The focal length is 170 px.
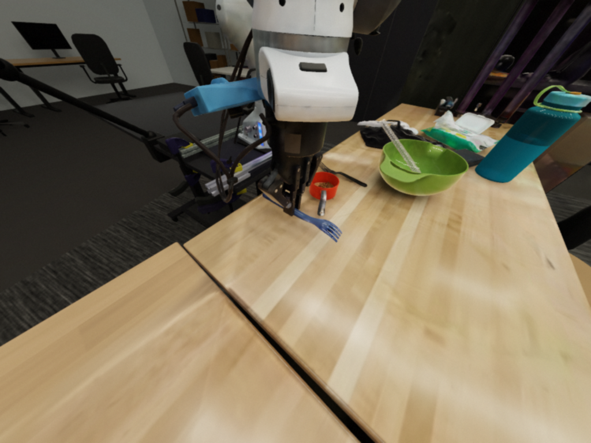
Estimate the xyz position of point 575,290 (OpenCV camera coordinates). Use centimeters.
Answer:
(47.5, 11.7, 29.1)

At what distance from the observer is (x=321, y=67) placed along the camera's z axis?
0.419 feet

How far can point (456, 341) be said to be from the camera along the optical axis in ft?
0.765

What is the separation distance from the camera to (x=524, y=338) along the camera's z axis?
0.785 ft

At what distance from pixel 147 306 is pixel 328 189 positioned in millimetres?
382

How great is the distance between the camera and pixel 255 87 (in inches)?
7.55

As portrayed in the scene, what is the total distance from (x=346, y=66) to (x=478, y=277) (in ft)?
1.288

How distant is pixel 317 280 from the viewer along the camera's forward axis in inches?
11.22

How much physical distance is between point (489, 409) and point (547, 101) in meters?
0.653

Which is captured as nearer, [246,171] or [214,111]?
[214,111]

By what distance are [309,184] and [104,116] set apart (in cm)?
73.9

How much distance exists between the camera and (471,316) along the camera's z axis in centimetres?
25.5

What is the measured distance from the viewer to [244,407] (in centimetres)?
18.3

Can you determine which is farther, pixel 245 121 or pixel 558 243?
pixel 245 121

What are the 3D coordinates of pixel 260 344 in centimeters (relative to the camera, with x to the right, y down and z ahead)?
(-4.5, 15.9, 22.1)

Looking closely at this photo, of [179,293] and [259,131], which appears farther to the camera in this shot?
[259,131]

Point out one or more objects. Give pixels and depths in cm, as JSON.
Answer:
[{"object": "clear straw", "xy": [404, 156], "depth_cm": 45.1}, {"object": "red measuring cup", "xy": [325, 177], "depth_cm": 45.6}, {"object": "purple stand", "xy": [511, 78], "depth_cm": 82.4}, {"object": "blue water bottle", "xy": [546, 130], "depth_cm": 40.7}, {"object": "blue plastic utensil", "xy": [324, 226], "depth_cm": 29.0}]

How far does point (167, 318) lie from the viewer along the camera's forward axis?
0.236m
